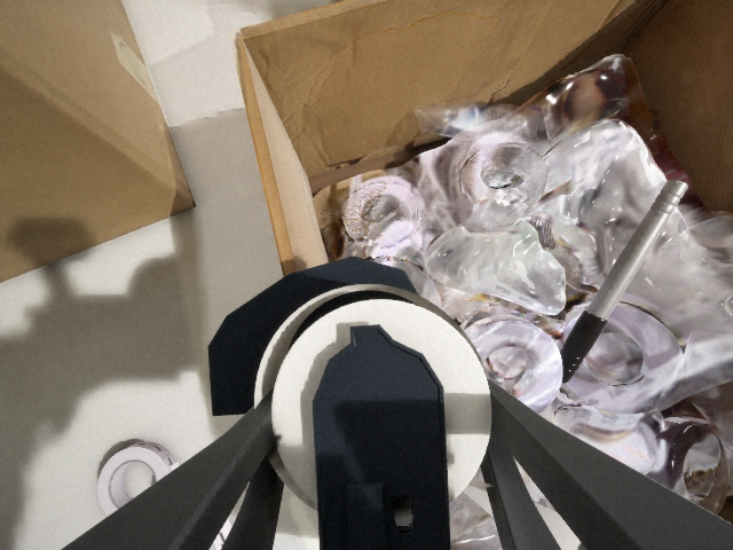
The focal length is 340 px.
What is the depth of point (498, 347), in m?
0.21
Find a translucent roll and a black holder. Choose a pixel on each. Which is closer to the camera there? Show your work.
Translucent roll: pixel (355, 204), depth ≈ 29.2 cm
Black holder: pixel (360, 452), depth ≈ 8.5 cm
Depths: 8.5 < 29.2
Answer: black holder
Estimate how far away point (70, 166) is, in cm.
23.4
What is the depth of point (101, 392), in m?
0.32
